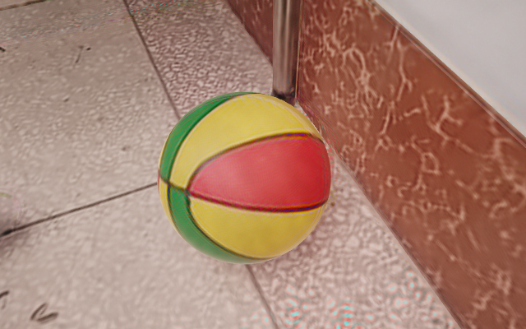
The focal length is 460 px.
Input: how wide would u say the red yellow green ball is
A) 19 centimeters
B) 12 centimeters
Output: A) 19 centimeters
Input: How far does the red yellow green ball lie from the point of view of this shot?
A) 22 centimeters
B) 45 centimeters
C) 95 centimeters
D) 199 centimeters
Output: B) 45 centimeters
